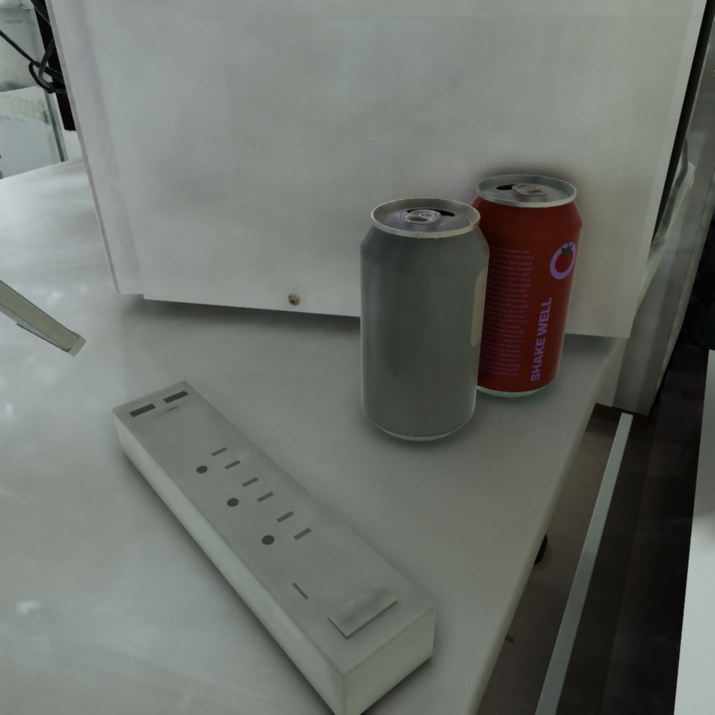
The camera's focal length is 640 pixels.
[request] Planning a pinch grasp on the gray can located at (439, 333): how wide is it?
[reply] Approximately 6.3 centimeters.
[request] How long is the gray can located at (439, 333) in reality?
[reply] around 13.0 centimeters
